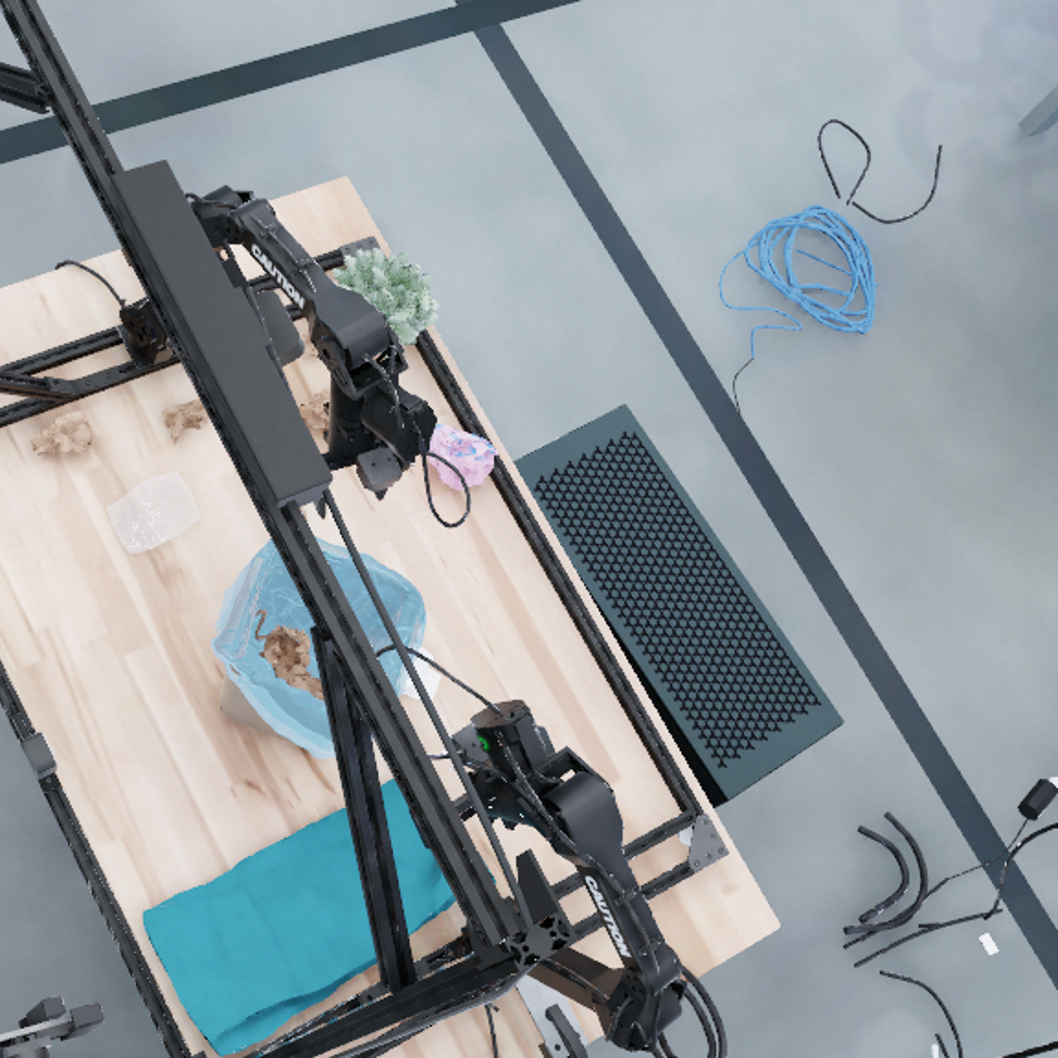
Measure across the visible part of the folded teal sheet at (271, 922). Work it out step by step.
Actual size ≈ 19.0 cm
Edge pixels: (240, 861), (314, 1004)
Size in the image = √((314 - 240)² + (1004 - 861)²) = 161 px
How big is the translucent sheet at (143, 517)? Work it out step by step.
Actual size ≈ 11.5 cm
Edge pixels: (116, 534), (189, 490)
Size in the image = √((189 - 116)² + (534 - 490)²) = 85 px
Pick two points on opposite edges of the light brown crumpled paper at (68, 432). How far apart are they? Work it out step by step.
Actual size ≈ 6.7 cm
Edge pixels: (38, 434), (91, 432)
Size in the image = √((91 - 38)² + (434 - 432)²) = 53 px
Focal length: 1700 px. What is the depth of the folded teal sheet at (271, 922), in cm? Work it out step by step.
Distance from the camera = focal length · actual size / size in the image = 1700 · 19.0 / 161 = 200.6 cm
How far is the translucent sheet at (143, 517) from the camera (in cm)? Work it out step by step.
Distance from the camera = focal length · actual size / size in the image = 1700 · 11.5 / 85 = 230.0 cm
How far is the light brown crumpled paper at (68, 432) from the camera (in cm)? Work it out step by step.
Distance from the camera = focal length · actual size / size in the image = 1700 · 6.7 / 53 = 214.9 cm
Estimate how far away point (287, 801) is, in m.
2.113
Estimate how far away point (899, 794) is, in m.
3.213
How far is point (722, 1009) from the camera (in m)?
2.958
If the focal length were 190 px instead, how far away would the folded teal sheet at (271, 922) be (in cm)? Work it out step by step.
Distance from the camera = focal length · actual size / size in the image = 190 · 19.0 / 161 = 22.4 cm
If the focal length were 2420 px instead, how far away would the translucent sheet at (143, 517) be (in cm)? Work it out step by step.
Distance from the camera = focal length · actual size / size in the image = 2420 · 11.5 / 85 = 327.4 cm
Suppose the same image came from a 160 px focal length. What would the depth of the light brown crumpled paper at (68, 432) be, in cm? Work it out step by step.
Distance from the camera = focal length · actual size / size in the image = 160 · 6.7 / 53 = 20.2 cm
